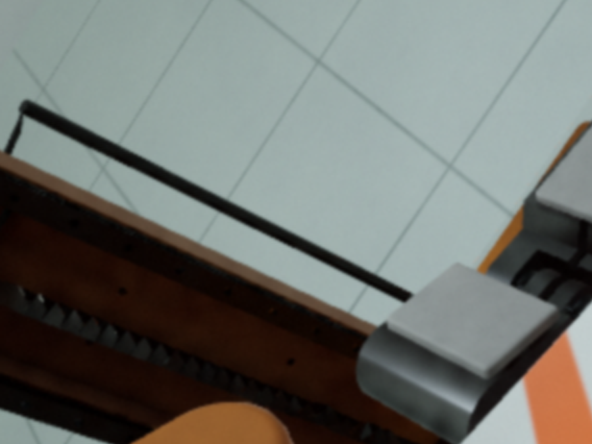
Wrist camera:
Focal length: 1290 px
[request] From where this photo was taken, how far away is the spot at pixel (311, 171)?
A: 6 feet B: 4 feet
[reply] A
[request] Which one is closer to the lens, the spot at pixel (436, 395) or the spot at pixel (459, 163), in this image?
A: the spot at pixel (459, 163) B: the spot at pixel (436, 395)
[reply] B
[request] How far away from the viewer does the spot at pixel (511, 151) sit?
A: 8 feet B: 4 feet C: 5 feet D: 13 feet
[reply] C
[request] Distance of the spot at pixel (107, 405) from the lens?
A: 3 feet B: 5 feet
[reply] A
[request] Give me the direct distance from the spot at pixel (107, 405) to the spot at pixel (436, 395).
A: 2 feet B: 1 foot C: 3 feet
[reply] A
